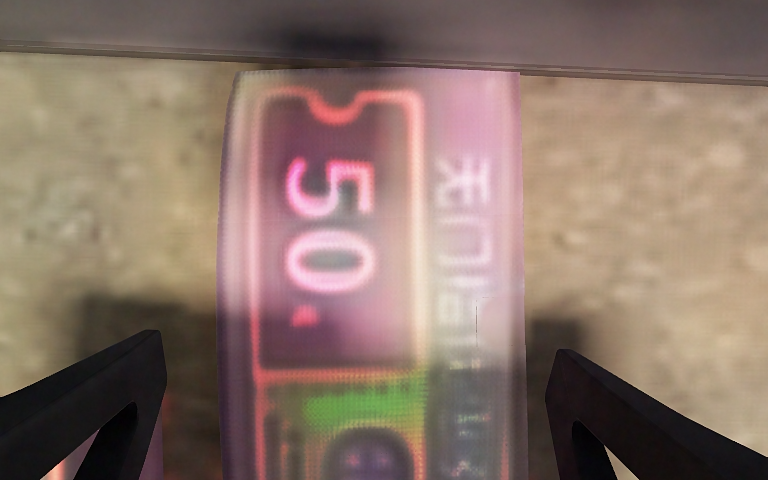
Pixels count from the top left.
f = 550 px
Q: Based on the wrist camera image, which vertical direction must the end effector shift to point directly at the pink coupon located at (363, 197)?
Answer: up
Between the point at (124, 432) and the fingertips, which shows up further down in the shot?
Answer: the point at (124, 432)
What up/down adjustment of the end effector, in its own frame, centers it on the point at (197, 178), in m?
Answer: up by 0.029
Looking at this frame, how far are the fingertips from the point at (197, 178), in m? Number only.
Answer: 0.058
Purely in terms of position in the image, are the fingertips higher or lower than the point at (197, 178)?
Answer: lower
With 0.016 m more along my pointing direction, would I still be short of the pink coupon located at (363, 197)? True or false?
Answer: true
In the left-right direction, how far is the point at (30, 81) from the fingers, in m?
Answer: left by 0.077
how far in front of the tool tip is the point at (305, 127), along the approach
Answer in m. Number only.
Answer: 0.036
